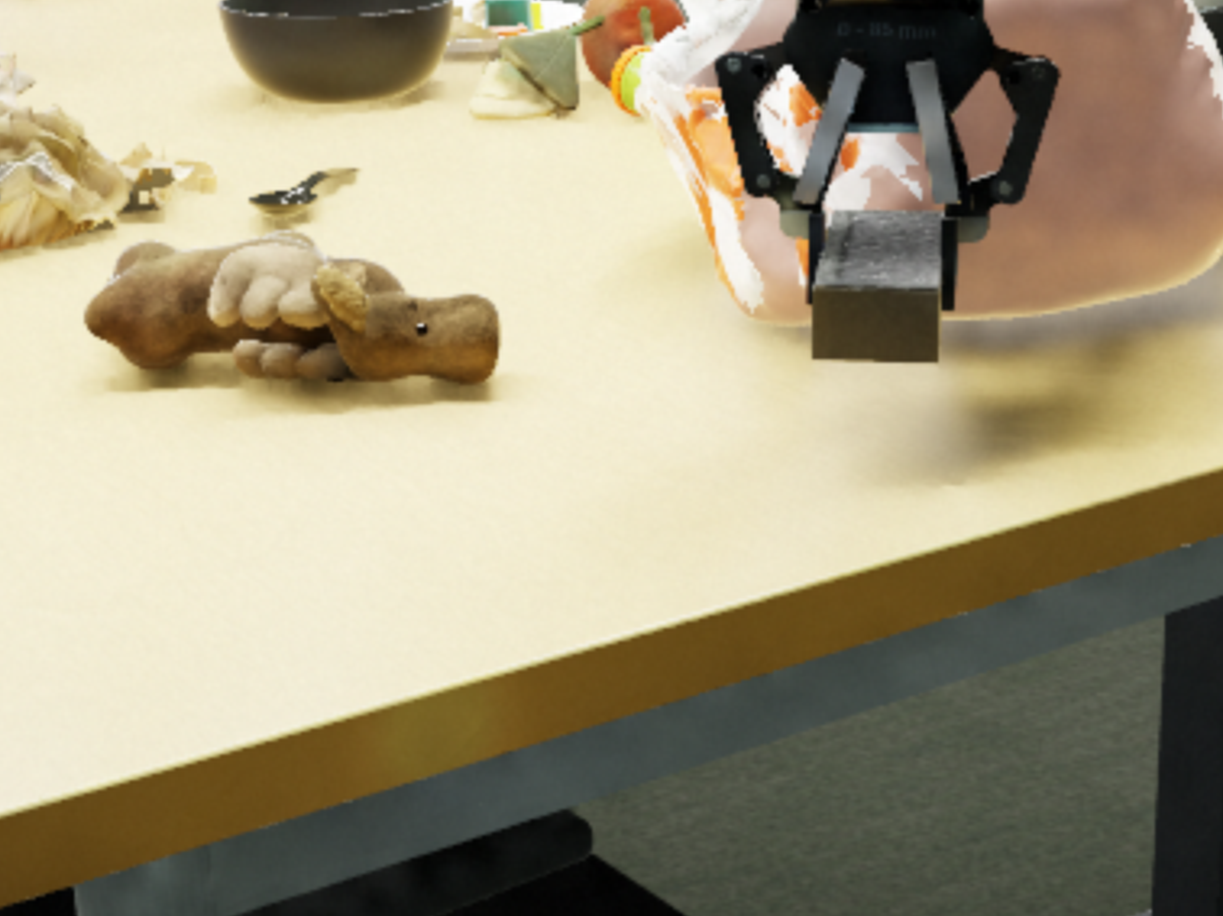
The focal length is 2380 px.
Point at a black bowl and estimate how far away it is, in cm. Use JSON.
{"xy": [370, 27], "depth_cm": 167.0}
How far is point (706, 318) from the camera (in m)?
1.181
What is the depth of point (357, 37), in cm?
166.9
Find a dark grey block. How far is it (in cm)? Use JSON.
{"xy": [871, 250], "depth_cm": 96.9}
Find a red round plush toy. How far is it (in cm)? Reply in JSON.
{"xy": [635, 21], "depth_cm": 170.9}
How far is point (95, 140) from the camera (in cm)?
160.3
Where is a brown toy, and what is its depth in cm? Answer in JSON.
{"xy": [160, 292], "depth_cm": 107.1}
